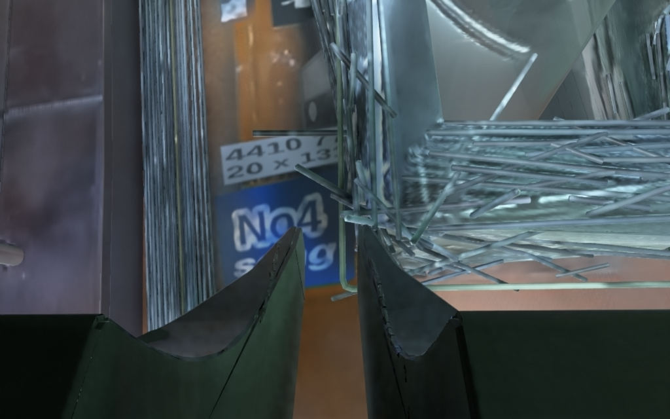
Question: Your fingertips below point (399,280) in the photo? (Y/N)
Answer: N.

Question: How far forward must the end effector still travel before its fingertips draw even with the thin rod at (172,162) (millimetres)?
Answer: Something like 179 millimetres.

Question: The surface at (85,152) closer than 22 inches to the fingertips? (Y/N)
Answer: Y

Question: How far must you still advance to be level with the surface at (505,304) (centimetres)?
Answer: 8.3 centimetres forward.

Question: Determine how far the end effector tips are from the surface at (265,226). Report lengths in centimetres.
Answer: Something like 24.6 centimetres.

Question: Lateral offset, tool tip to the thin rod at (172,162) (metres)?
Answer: Just about 0.111 metres left.

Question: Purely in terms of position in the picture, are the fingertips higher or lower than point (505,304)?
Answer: In the picture, the fingertips appear higher than point (505,304).

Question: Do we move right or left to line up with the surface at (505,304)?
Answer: Confirmed: right.

